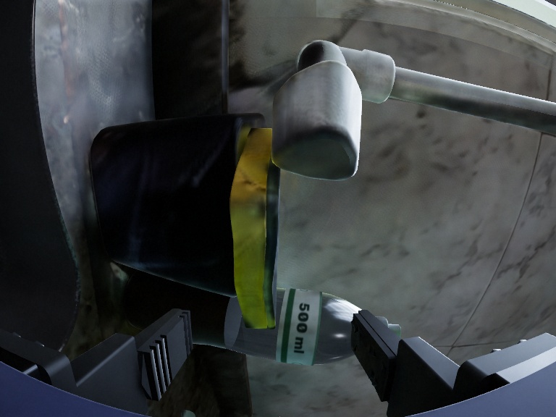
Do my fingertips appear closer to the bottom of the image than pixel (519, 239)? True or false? True.
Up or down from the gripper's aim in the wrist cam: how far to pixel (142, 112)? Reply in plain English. To bring the jaws onto pixel (142, 112) vertically in the wrist view, the gripper should travel 13.6 cm up.
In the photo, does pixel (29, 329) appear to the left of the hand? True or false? true
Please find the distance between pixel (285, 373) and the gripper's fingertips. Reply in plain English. Straight-line range from the fingertips to pixel (285, 373): 41.2 cm.
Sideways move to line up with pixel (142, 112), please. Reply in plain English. The lateral offset of pixel (142, 112) from the gripper fingertips is 12.0 cm left.
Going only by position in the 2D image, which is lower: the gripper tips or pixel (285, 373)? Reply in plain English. Pixel (285, 373) is lower in the 2D image.
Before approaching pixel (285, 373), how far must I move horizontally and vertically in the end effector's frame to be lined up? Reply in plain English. In the end effector's frame, pointing the fingers straight at pixel (285, 373) calls for a shift of 1.6 cm right and 23.1 cm down.
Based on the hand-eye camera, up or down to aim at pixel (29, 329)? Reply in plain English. For the jaws to point directly at pixel (29, 329), the camera frame direction is down.
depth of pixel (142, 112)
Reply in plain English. The distance from the camera to pixel (142, 112) is 22.6 cm.
